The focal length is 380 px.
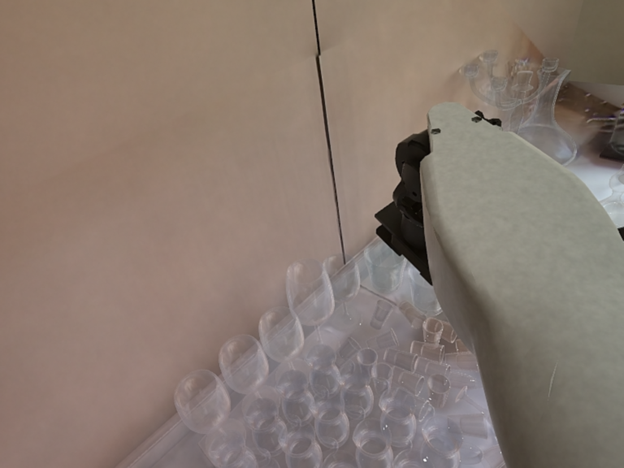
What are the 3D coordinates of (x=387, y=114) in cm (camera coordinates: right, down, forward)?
(14.8, -23.3, 75.1)

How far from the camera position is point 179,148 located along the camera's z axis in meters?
0.46

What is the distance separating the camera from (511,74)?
45.04 inches

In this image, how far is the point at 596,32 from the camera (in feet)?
4.67

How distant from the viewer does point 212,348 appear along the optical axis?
62.0cm

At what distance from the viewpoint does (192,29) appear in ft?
1.39

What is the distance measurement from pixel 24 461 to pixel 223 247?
344mm

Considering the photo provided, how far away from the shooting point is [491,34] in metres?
0.96

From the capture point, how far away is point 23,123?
34.4cm

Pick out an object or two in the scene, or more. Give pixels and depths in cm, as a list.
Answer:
- small clear glass [384, 311]: 72.6 cm
- wine glass [201, 390]: 56.8 cm

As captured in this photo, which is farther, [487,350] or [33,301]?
[33,301]

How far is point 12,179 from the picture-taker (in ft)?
1.16

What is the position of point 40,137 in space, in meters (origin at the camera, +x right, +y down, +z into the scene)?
(-0.252, -0.089, 0.356)

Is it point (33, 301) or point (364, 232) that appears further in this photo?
point (364, 232)

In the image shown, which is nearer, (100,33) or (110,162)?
(100,33)

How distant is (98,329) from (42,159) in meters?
0.21

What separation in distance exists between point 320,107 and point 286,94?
78mm

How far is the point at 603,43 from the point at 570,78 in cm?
15.3
